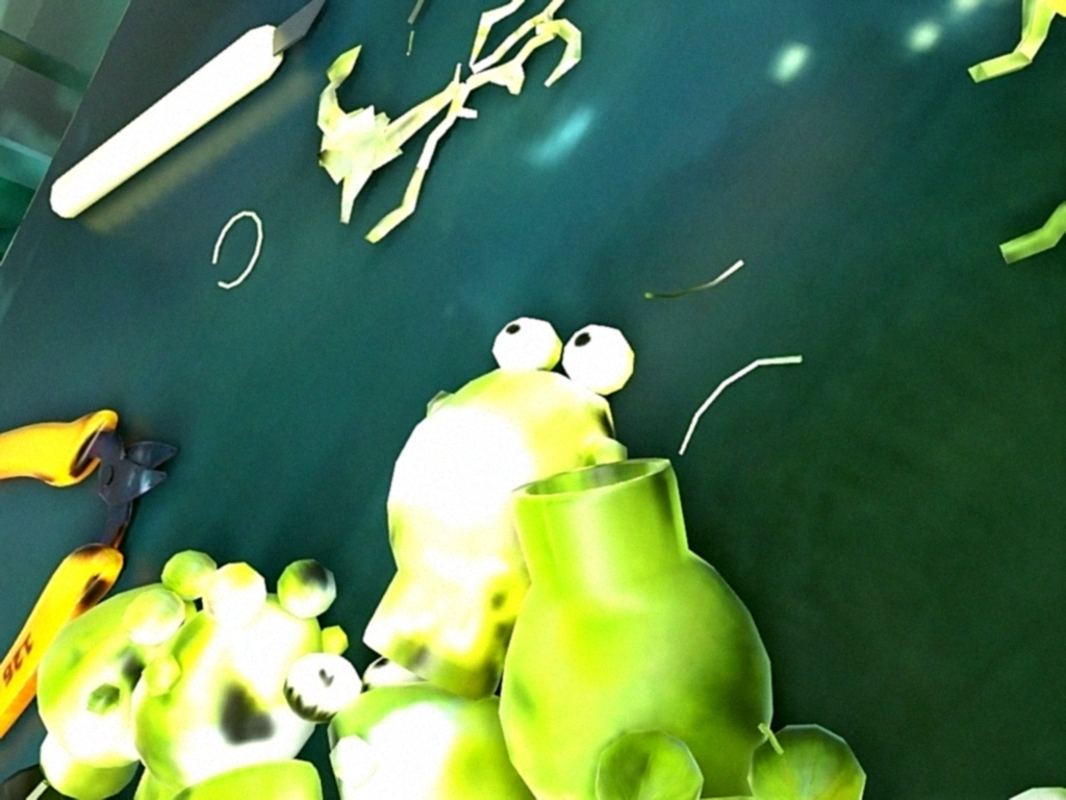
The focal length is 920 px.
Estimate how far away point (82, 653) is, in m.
0.18
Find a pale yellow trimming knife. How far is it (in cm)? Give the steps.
Location: (242, 71)
Edge pixels: (175, 88), (203, 124)
Span in pixels = √((203 − 175)² + (124 − 88)²) = 46 px
Real span ≈ 1.2 cm
Distance = focal length × real span ÷ span in pixels = 920 × 1.2 ÷ 46 = 24.0 cm
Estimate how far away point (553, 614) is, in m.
0.11
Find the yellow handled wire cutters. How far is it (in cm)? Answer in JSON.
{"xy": [76, 582], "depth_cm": 23.2}
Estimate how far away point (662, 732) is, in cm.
9.9
